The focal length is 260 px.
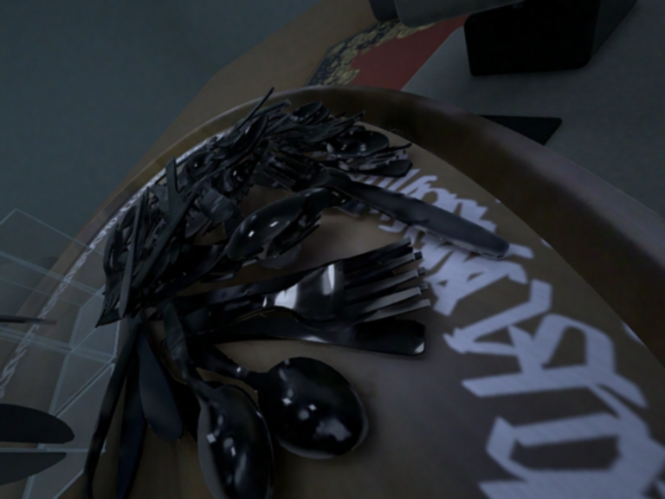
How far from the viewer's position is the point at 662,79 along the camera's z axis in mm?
280

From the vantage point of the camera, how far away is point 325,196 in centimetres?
13.8

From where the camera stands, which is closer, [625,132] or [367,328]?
[367,328]

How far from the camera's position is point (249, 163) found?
19.9 cm

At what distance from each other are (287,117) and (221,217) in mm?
80

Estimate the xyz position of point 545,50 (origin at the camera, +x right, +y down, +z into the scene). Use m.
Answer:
(0.281, -0.263, 0.348)

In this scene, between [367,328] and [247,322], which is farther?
[247,322]

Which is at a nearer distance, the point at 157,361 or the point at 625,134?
the point at 157,361

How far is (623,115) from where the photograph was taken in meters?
0.28

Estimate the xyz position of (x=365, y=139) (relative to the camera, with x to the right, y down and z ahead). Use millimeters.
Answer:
(24, -79, 188)

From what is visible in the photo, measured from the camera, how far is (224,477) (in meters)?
0.10

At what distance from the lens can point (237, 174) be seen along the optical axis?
0.655 ft

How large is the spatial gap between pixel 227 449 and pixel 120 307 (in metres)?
0.10

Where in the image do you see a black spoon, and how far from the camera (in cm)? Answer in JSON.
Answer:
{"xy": [364, 144], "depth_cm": 18.7}

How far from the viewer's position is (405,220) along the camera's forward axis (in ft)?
0.40

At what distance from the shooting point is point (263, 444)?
9.6 cm

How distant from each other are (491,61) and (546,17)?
0.275 ft

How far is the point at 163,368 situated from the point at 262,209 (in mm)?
113

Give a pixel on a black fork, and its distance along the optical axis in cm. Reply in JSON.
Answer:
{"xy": [331, 301], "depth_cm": 11.2}
